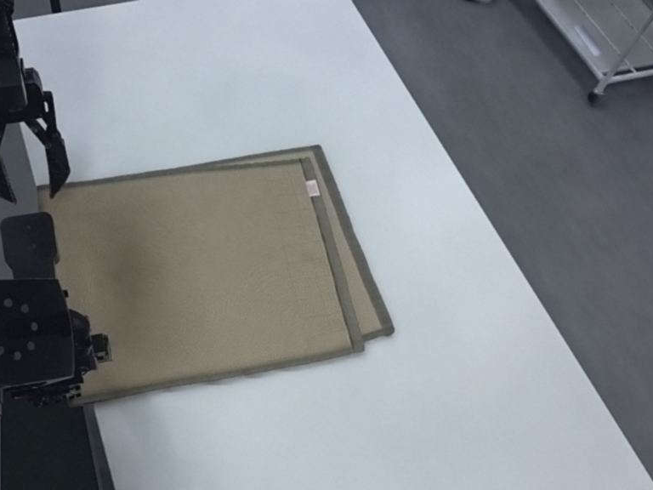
Measured from the camera, the rack seen at <652, 12> is 2.277 m away.
Measured point to point, the rack seen at <652, 12> and the spot at <184, 223> are 1.758 m apart.
Measured from the camera, the farther of the spot at <616, 400> and the spot at <543, 170> is the spot at <543, 170>.
Seen from the camera, the spot at <59, 243> lies at a depth of 1.028 m.
Measured in 3D, the distance from the spot at <139, 127> to the spot at <413, 377> is 0.546 m.
The spot at <53, 252> lies at a distance from the spot at <543, 170> of about 1.855 m.
In this photo, of the spot at <53, 252> and the spot at <413, 377>, the more distant one is the spot at <413, 377>.
